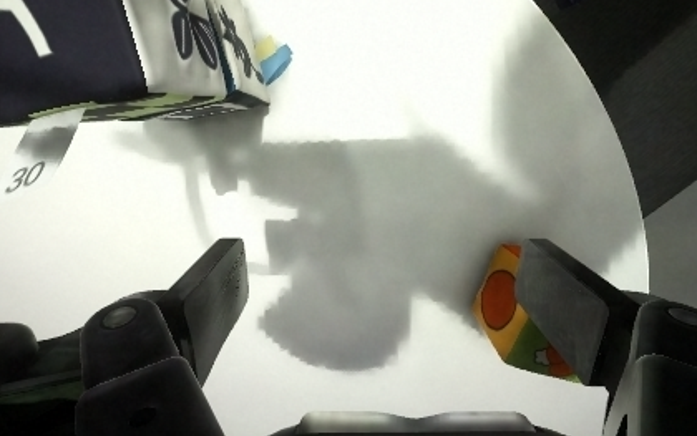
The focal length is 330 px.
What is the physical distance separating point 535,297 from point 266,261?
0.844ft

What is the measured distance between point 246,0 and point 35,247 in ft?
0.954

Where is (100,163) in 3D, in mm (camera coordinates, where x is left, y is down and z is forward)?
(210, -46, 285)

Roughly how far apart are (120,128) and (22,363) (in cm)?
27.7

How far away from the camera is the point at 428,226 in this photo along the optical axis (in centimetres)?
30.0

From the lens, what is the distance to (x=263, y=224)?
0.988ft

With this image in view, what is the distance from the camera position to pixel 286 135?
0.276m

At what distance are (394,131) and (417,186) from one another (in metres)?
0.052

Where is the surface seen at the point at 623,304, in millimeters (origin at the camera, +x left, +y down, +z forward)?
(-55, 17, 65)

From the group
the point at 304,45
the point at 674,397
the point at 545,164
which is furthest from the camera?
the point at 545,164

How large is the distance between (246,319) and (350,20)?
28.4 centimetres

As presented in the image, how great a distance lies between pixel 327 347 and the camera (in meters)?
0.343

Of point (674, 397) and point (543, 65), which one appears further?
point (543, 65)

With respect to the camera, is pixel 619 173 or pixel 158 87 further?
pixel 619 173

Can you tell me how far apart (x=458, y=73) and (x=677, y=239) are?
110.8 cm

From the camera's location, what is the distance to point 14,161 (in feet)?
0.358

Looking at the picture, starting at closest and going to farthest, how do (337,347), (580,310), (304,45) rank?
(580,310) → (304,45) → (337,347)

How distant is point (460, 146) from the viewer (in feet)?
0.909

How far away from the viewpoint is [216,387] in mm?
361

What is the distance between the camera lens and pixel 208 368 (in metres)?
0.077

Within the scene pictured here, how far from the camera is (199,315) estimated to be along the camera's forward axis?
73 millimetres

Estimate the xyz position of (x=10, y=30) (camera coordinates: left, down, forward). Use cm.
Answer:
(10.8, -6.0, 10.9)
